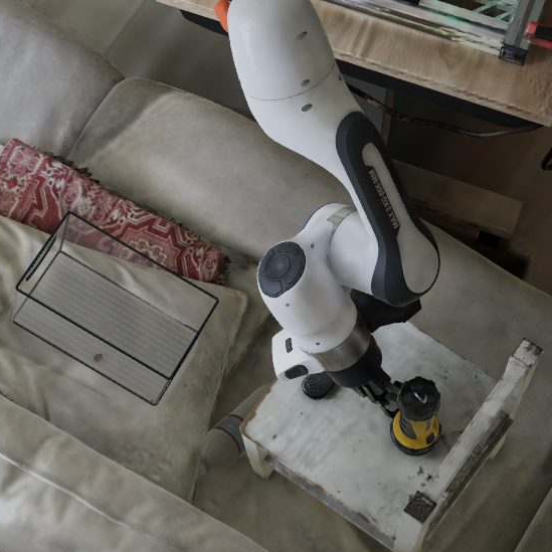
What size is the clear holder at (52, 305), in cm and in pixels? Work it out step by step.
Real size ≈ 27.2 cm
Opposite edges: (32, 261), (188, 353)
Size in the image = √((188 − 32)² + (353 − 261)²) = 181 px
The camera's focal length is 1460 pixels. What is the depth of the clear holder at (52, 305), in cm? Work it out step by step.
Distance from the camera = focal length × real size / size in the image = 1460 × 27.2 / 181 = 219.4 cm
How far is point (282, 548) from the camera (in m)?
2.252
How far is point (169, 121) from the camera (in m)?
2.446
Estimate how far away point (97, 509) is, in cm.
190.1
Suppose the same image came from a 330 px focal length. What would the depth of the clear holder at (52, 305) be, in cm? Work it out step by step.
Distance from the camera = focal length × real size / size in the image = 330 × 27.2 / 181 = 49.6 cm
